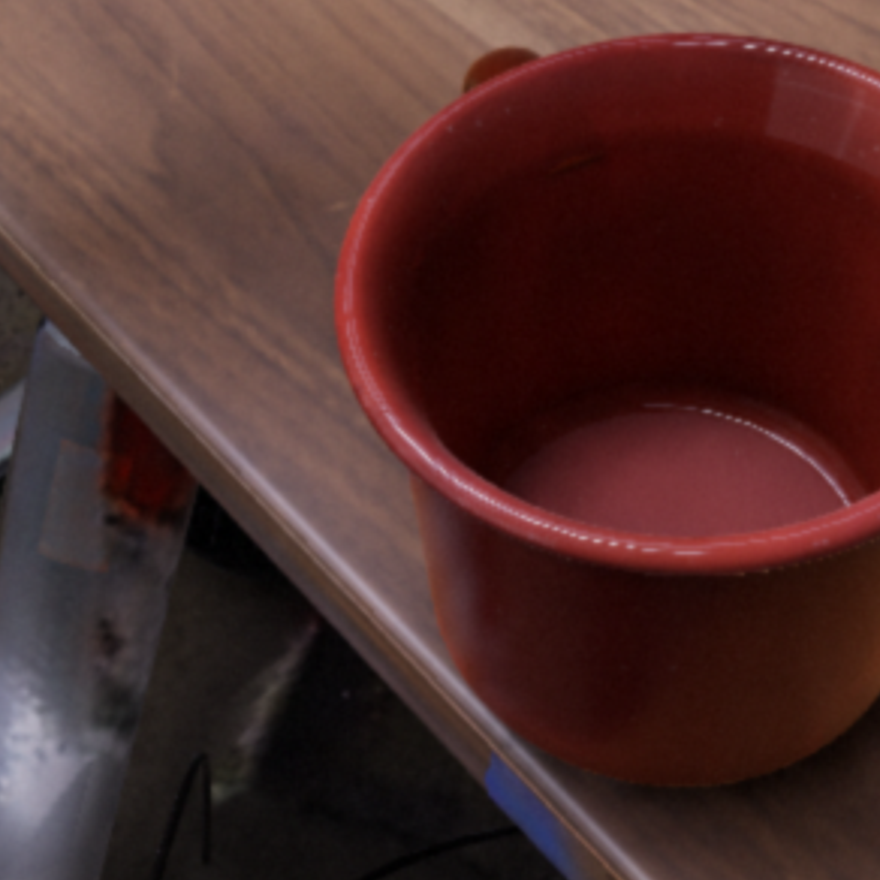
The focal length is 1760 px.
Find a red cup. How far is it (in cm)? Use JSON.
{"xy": [658, 296], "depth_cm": 29.9}
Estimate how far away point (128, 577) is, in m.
0.98
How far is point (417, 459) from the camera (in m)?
0.23
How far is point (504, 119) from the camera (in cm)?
26.5
